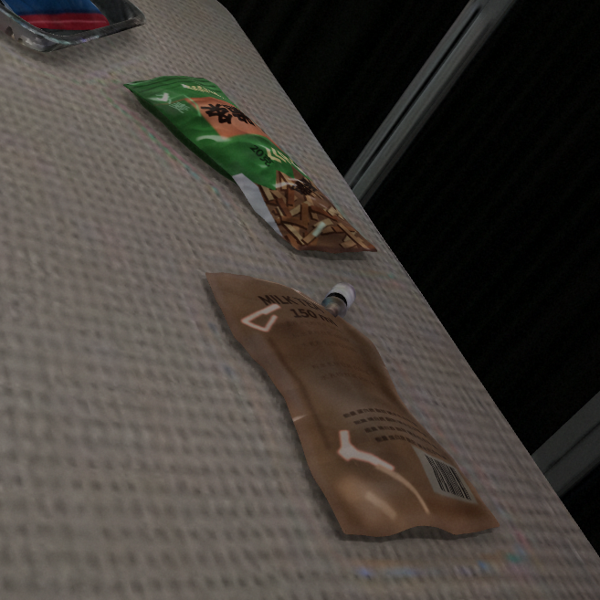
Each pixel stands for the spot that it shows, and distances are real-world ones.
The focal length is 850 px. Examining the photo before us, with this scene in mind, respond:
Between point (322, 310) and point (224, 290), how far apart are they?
6.9 centimetres

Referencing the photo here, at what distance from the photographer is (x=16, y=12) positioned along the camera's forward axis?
621mm

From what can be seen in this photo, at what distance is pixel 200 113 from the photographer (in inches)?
24.48

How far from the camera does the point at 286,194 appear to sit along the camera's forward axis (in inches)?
24.12

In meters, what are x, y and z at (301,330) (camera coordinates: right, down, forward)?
(0.001, 0.017, 0.472)

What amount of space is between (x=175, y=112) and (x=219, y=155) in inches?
1.82

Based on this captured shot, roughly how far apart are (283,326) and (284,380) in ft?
0.123

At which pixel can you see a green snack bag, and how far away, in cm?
(217,138), 61.5 cm

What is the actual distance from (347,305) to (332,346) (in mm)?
74

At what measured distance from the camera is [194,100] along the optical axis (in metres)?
0.632

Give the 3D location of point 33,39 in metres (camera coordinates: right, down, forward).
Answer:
(-0.185, -0.179, 0.600)

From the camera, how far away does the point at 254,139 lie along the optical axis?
0.629 meters

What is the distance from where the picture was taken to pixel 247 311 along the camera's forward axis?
47.0 cm

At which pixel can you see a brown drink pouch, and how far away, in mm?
[408, 478], 408 mm

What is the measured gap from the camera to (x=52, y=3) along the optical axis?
0.653m

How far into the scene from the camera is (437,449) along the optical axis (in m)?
0.468
